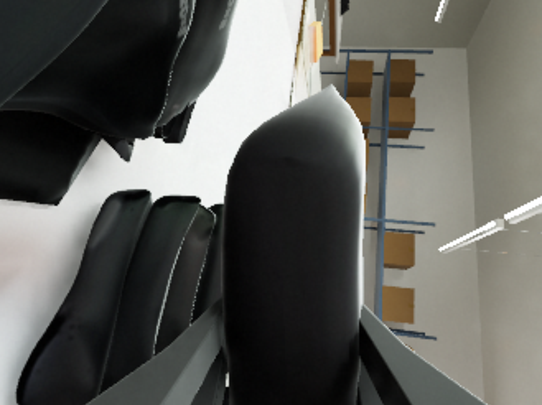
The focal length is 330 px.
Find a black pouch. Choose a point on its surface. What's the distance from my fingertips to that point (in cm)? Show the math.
Where the fingertips would meet: at (288, 312), depth ≈ 11.0 cm
Black pouch: at (310, 325), depth ≈ 8.1 cm
Ahead = object depth − fingertip depth = 8.1 − 11.0 = -2.9 cm
Right of the fingertips ≈ 0.6 cm
Down from the fingertips ≈ -0.7 cm
Total distance = √(ahead² + right² + down²) = √((-2.9)² + 0.6² + (-0.7)²) = 3.0 cm
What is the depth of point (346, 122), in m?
0.096
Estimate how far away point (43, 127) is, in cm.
20.9
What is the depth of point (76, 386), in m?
0.214
